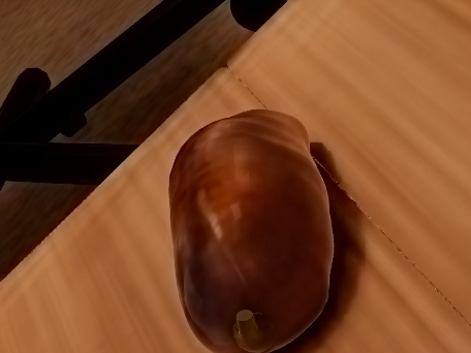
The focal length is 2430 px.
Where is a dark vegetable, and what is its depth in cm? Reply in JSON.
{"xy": [224, 214], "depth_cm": 66.6}
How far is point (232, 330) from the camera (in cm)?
66.1
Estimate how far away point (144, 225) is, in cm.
84.6
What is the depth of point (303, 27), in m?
0.877
